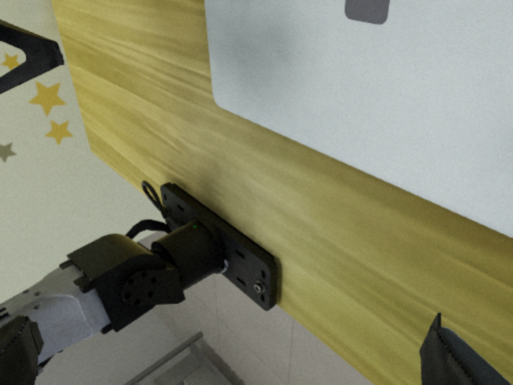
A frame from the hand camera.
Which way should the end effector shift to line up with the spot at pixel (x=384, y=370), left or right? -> right
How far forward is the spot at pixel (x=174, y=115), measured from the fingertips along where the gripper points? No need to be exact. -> 36cm
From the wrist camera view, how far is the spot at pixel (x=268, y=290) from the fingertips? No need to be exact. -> 33cm
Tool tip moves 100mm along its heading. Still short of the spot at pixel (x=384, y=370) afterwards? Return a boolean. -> true
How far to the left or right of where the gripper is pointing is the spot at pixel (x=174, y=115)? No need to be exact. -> left 9cm
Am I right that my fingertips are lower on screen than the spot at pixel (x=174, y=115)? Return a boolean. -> true
